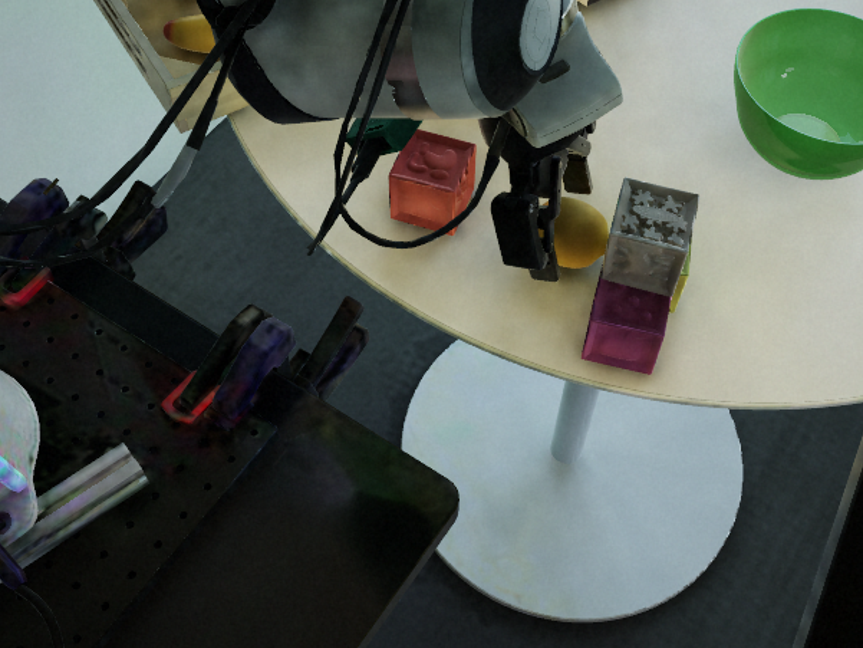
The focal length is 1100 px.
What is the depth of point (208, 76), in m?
0.896
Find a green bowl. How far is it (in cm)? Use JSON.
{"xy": [793, 101], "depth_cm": 96.9}
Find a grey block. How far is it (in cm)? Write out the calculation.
Pixel: (651, 263)
Opposite edges: (637, 288), (663, 185)
Size in the image = √((663 - 637)² + (288 - 185)²) = 106 px
Real size ≈ 7.6 cm
Distance = focal length · real size / size in the image = 1100 · 7.6 / 106 = 78.9 cm
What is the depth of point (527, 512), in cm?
185.8
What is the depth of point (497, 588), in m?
1.783
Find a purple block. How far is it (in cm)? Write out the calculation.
Pixel: (632, 319)
Opposite edges: (589, 317), (664, 336)
Size in the image = √((664 - 589)² + (336 - 317)²) = 77 px
Real size ≈ 5.4 cm
Distance = focal length · real size / size in the image = 1100 · 5.4 / 77 = 77.1 cm
